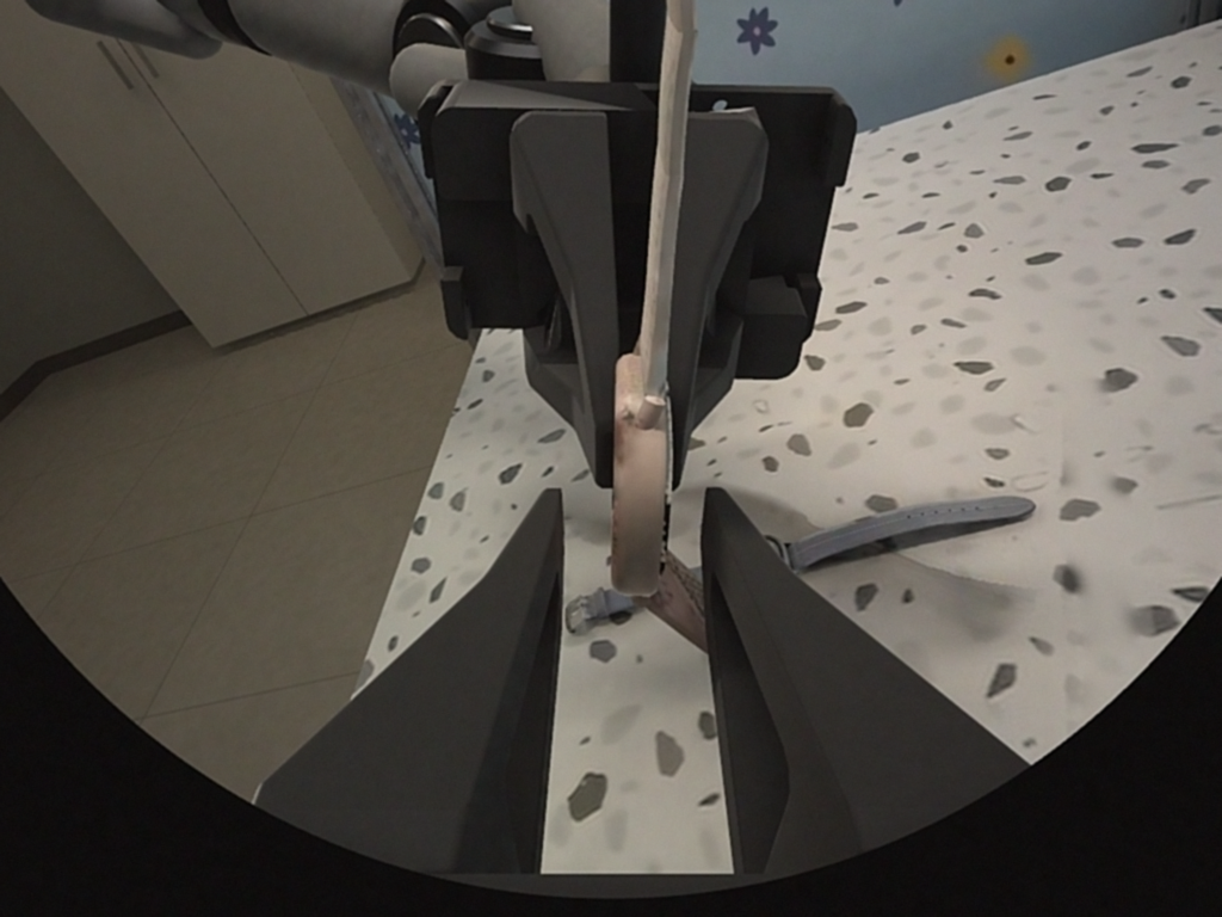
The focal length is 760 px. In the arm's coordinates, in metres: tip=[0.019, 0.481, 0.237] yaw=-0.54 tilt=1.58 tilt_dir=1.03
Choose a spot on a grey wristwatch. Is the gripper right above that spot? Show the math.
Grey wristwatch: pixel (1010, 506)
Going straight down, the gripper lands at: (813, 895)
Gap right in the picture ≈ 0.119 m
Gap up in the picture ≈ 0.148 m
Picture right, in the arm's axes = (cos(yaw), sin(yaw)) = (cos(-0.54), sin(-0.54)) = (0.858, -0.514)
Picture up, in the arm's axes = (-sin(yaw), cos(yaw)) = (0.514, 0.858)
Move = gap right * picture right + gap up * picture up = 0.119 * (0.858, -0.514) + 0.148 * (0.514, 0.858) = (0.178, 0.066) m
Goal = tip + move = (0.019, 0.481) + (0.178, 0.066) = (0.197, 0.547) m
Length of the move = sqrt(0.178^2 + 0.066^2) = 0.190 m
Lined up (within 0.02 m)? 0.190 >= 0.02, so no
